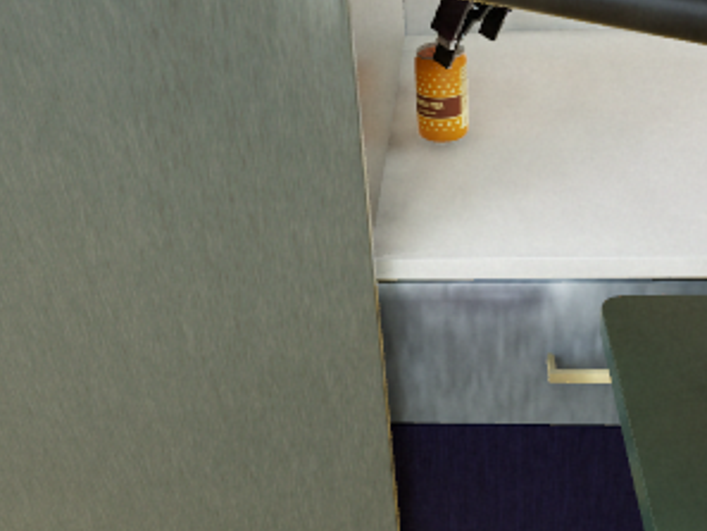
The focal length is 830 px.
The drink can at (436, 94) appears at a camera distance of 34.9 inches.
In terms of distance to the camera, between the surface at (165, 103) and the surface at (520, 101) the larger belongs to the surface at (520, 101).
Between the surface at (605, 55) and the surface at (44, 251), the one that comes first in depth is the surface at (44, 251).
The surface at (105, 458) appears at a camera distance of 35.3 inches.
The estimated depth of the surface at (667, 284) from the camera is 28.8 inches.
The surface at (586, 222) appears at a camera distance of 30.2 inches.
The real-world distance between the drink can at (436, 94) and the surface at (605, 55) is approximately 13.8 inches.
